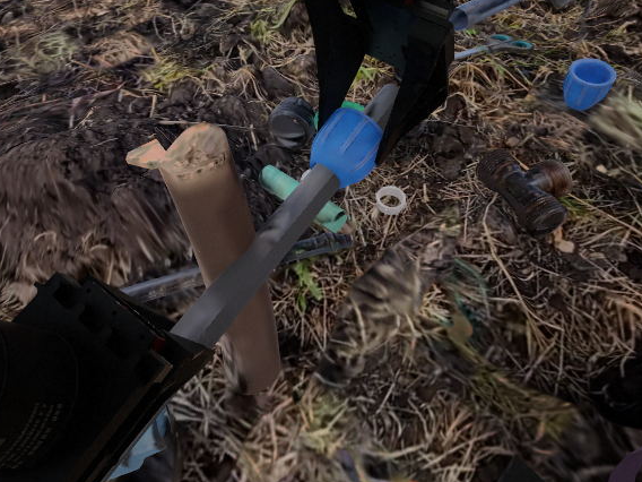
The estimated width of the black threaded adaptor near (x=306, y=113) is 0.055 m.
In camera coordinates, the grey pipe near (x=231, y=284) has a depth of 0.283 m.
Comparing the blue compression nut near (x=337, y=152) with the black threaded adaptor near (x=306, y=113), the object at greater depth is the black threaded adaptor.
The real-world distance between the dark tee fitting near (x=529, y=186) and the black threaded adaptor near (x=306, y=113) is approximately 0.266 m.
